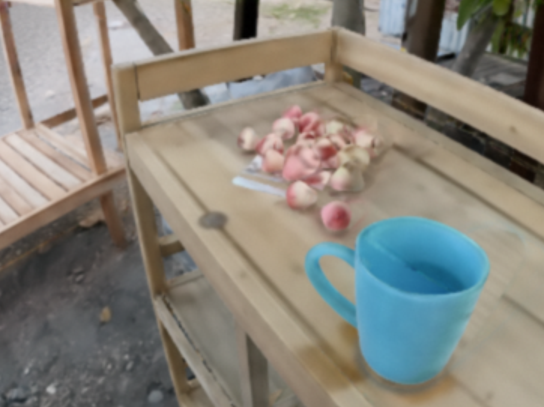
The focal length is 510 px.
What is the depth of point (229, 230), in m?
0.529
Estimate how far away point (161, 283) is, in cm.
88.0
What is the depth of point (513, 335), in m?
0.415
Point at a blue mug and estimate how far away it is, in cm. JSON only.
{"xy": [421, 298], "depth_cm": 30.1}
